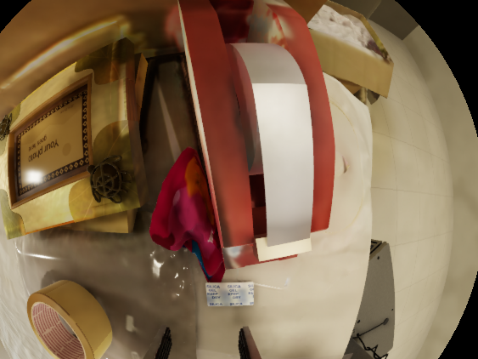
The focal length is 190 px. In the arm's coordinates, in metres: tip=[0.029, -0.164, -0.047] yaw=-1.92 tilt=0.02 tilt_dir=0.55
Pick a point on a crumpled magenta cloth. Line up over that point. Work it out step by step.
Crumpled magenta cloth: pixel (182, 213)
Where the gripper would land: (207, 312)
Gap right in the image ≈ -0.016 m
Gap up in the image ≈ 0.100 m
Image right, in the arm's axes = (cos(yaw), sin(yaw)) = (cos(-1.92), sin(-1.92)) = (-0.342, -0.940)
Image up, in the arm's axes = (-sin(yaw), cos(yaw)) = (0.940, -0.342)
Move = gap right × image right + gap up × image up = -0.016 × (-0.342, -0.940) + 0.100 × (0.940, -0.342) = (0.099, -0.019) m
Goal = tip + move = (0.029, -0.164) + (0.099, -0.019) = (0.128, -0.183) m
Distance to move = √(0.099² + (-0.019)²) = 0.101 m
Lined up before moving (within 0.02 m)? 0.101 ≥ 0.02, so no
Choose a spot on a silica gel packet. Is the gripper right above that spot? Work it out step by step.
Silica gel packet: pixel (221, 295)
Where the gripper would land: (207, 312)
Gap right in the image ≈ 0.014 m
Gap up in the image ≈ 0.022 m
Image right, in the arm's axes = (cos(yaw), sin(yaw)) = (cos(-1.92), sin(-1.92)) = (-0.342, -0.940)
Image up, in the arm's axes = (-sin(yaw), cos(yaw)) = (0.940, -0.342)
Move = gap right × image right + gap up × image up = 0.014 × (-0.342, -0.940) + 0.022 × (0.940, -0.342) = (0.016, -0.021) m
Goal = tip + move = (0.029, -0.164) + (0.016, -0.021) = (0.045, -0.185) m
Distance to move = √(0.016² + (-0.021)²) = 0.026 m
Lined up (within 0.02 m)? 0.026 ≥ 0.02, so no
